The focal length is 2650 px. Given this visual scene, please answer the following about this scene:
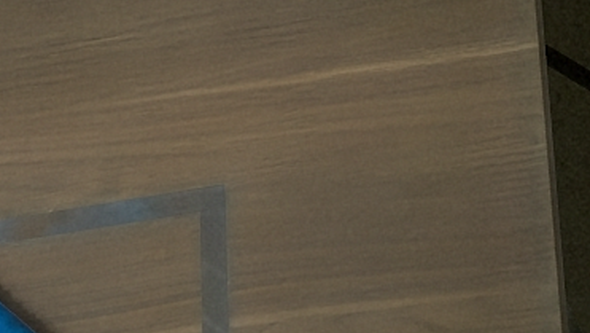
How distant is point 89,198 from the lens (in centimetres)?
180.6

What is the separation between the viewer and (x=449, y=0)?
1791mm

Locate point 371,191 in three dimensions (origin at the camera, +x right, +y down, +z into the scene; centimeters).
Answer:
(5.0, 1.7, 174.9)

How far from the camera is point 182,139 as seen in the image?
1.805 meters

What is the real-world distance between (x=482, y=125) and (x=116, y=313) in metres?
0.273

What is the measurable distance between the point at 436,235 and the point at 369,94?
116 millimetres

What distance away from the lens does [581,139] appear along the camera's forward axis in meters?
2.688

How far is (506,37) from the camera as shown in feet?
5.799

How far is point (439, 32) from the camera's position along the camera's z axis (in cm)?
178.3

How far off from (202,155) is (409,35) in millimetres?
161

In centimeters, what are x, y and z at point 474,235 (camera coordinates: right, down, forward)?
(11.6, 4.4, 171.5)

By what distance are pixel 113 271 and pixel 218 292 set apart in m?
0.078

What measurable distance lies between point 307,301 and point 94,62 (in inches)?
9.83

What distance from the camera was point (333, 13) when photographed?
181.2 centimetres

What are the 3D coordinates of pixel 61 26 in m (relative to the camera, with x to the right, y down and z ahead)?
(-0.165, -0.099, 1.870)

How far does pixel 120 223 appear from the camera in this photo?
70.52 inches

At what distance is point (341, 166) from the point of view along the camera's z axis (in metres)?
1.763
